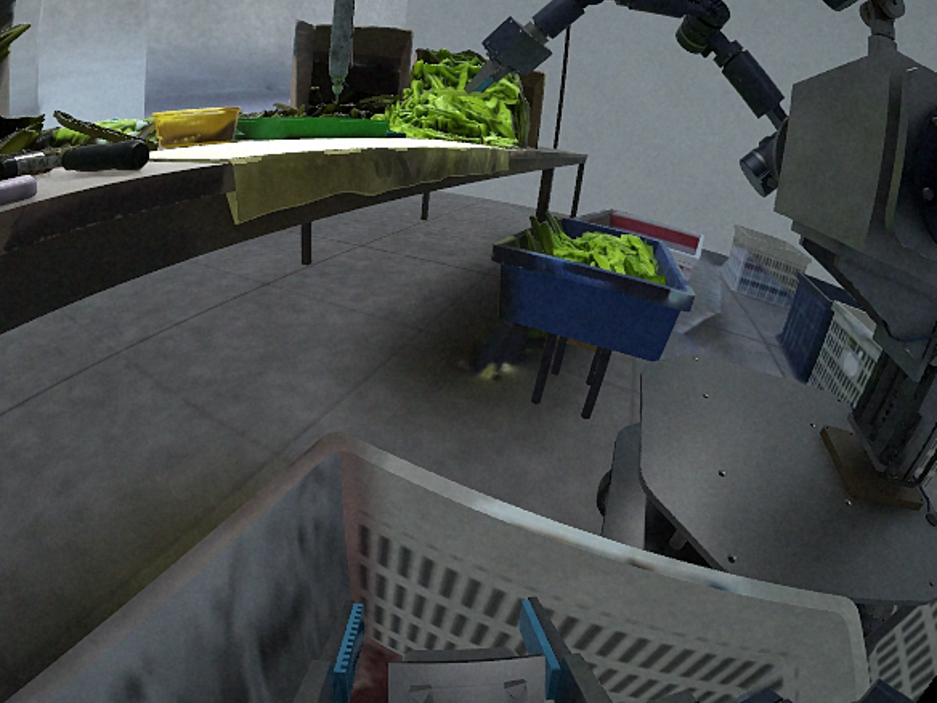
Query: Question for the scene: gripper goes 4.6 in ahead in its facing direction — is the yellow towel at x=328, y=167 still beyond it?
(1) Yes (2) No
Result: (1)
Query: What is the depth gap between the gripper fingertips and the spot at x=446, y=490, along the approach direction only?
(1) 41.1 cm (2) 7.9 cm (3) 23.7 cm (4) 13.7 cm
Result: (3)
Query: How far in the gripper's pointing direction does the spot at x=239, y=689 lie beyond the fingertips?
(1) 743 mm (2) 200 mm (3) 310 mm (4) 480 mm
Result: (2)
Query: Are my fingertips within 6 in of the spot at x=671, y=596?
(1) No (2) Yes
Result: (1)
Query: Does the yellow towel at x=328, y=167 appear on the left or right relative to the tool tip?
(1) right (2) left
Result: (2)
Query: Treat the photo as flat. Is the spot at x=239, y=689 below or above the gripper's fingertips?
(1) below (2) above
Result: (1)
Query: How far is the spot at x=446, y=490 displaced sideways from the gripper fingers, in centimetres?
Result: right by 1.4 cm
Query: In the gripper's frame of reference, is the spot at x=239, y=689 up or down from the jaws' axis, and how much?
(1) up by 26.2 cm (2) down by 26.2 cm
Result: (2)
